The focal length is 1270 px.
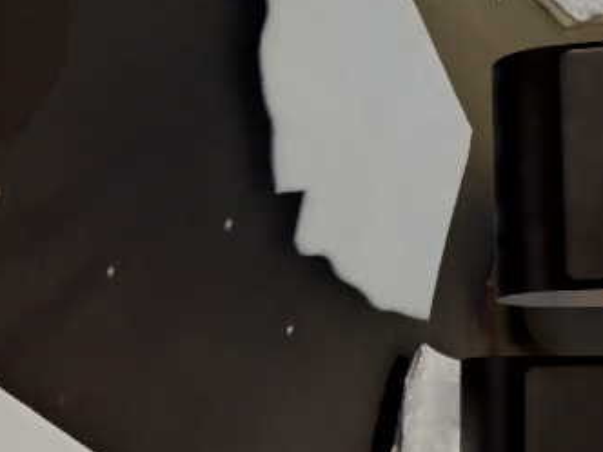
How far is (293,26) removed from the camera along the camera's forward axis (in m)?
0.24

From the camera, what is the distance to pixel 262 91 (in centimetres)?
24.2

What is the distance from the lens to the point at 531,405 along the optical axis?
142 mm

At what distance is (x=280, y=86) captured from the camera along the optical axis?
0.24 m

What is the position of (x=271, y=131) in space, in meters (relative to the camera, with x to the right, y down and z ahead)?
(-0.006, -0.018, 0.245)

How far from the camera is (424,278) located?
289 mm

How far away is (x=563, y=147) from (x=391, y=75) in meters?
0.13

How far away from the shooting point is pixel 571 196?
14.3 centimetres

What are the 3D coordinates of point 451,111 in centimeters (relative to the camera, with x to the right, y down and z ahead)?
(3.4, -2.6, 28.9)

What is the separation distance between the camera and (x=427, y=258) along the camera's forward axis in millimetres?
289

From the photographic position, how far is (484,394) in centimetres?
14.7

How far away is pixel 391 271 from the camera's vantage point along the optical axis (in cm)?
27.9

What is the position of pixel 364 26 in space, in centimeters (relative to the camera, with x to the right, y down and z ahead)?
(1.3, -4.1, 26.2)
